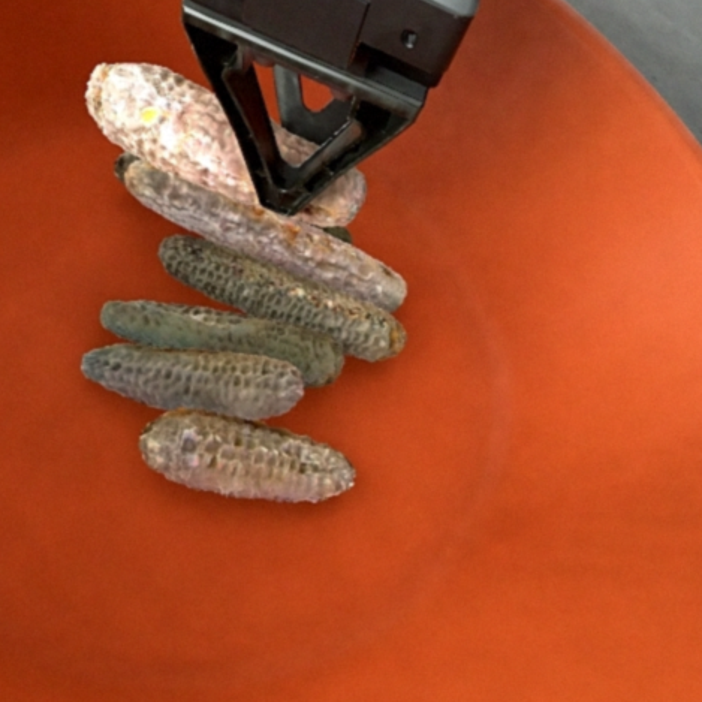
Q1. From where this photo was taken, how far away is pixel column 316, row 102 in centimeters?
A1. approximately 32.7 centimetres

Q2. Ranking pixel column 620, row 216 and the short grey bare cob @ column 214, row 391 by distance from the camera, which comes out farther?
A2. pixel column 620, row 216

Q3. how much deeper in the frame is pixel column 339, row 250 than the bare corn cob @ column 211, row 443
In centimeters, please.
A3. approximately 6.6 centimetres

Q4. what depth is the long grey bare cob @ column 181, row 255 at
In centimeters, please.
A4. approximately 25.1 centimetres

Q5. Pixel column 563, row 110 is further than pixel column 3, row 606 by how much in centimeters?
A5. approximately 9.5 centimetres

